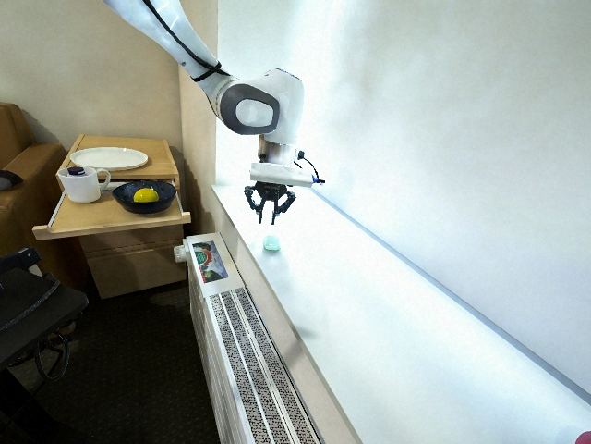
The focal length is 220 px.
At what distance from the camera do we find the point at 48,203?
90.3cm

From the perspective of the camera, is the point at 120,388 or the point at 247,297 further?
the point at 120,388

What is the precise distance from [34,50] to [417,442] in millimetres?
1806

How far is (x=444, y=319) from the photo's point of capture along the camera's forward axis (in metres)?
0.51

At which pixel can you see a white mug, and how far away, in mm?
[84, 193], 729 mm

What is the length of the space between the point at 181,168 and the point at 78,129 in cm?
52.2

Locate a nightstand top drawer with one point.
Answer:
[65,215]

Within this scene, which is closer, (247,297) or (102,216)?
(247,297)

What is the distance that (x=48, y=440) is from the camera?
702mm

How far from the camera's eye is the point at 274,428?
42.4 cm

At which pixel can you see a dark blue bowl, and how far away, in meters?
(129, 190), 0.803 meters

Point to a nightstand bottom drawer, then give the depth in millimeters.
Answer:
(145, 271), 1149 millimeters

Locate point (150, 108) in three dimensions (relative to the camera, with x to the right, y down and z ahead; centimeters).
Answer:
(-83.2, -64.7, 128.3)

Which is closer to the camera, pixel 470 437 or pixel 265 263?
pixel 470 437

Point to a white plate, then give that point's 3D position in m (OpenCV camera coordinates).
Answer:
(111, 156), at (-0.822, -0.290, 1.001)

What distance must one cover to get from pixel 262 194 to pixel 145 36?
1223 millimetres

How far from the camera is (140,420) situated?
838 mm

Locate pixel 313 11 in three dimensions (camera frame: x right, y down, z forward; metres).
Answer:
(0.059, -0.692, 0.739)

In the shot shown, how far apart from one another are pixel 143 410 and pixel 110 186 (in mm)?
868

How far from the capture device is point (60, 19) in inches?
38.26

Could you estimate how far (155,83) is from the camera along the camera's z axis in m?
1.24

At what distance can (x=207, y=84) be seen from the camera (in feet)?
1.54
